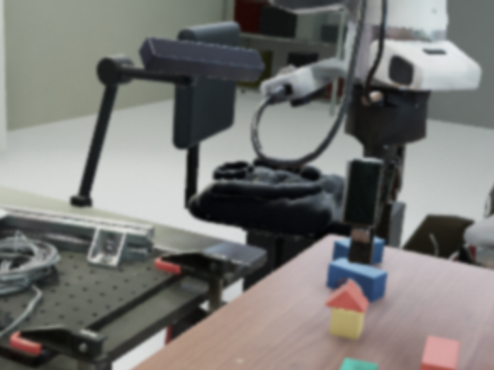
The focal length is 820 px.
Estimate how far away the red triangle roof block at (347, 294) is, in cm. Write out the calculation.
Real size ≈ 3.3 cm
Opposite edges: (332, 292), (366, 298)
Apparent size = √((366 - 332)² + (298 - 292)²) = 35 px
Depth = focal length · real size / apparent size = 820 · 3.3 / 35 = 77.3 cm
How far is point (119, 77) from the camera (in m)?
1.227
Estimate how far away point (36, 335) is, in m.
0.812
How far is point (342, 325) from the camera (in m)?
0.806
